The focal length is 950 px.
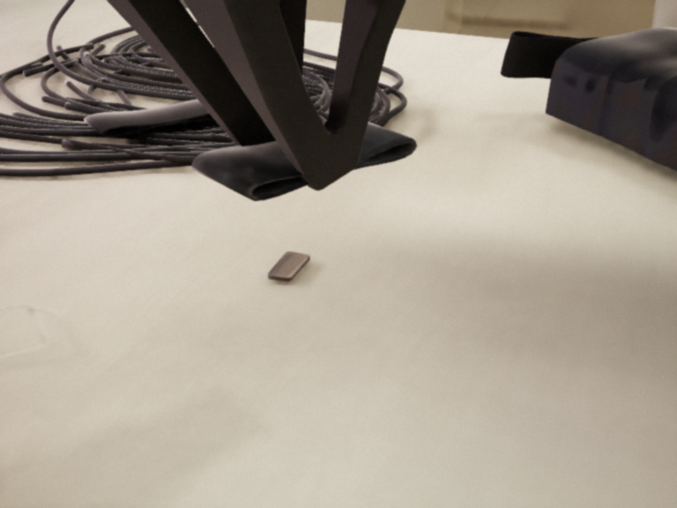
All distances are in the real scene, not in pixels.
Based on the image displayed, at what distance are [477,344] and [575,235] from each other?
0.095 metres

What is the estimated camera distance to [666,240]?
1.189ft

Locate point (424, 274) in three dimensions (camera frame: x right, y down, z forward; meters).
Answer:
(0.030, 0.007, 0.332)

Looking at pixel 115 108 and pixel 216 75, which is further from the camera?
pixel 115 108

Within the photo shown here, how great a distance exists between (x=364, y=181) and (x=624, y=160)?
0.125 m

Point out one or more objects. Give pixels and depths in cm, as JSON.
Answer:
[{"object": "small brown block", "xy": [287, 267], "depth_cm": 32.9}, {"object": "black cords", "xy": [38, 139], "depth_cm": 44.4}]

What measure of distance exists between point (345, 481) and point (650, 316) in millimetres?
131

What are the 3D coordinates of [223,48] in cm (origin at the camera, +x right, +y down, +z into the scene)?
(-2.4, -4.3, 19.7)

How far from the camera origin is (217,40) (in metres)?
0.196

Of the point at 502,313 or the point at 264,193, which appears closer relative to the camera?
the point at 264,193

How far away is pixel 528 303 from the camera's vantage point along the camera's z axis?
1.033ft

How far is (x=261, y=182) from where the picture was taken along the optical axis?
0.224m

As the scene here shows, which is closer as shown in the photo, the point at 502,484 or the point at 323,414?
the point at 502,484

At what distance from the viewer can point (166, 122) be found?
443mm

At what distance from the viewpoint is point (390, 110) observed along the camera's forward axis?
1.603 ft

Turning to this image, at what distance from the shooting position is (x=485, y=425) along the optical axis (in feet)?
0.831

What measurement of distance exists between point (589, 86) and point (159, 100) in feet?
0.733

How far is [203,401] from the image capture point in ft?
0.855
